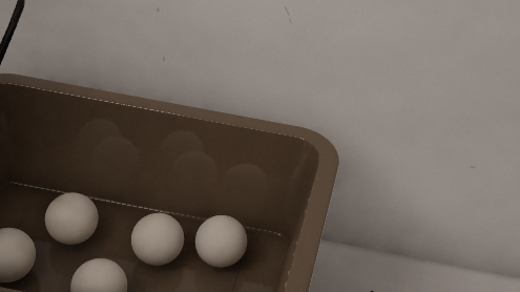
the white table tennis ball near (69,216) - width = 0.04m
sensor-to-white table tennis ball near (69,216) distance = 0.72m
